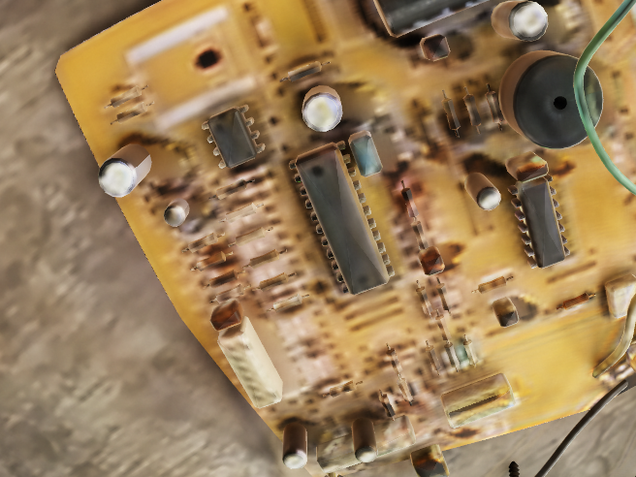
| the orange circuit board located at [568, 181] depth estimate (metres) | 0.110 |
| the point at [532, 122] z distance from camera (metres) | 0.097 |
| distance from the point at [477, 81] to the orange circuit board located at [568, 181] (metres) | 0.027 |
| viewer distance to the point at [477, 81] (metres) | 0.103 |
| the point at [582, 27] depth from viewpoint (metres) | 0.099 |
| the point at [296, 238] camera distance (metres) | 0.114 |
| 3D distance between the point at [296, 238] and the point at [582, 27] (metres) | 0.066 |
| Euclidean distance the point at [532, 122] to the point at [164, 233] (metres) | 0.069 |
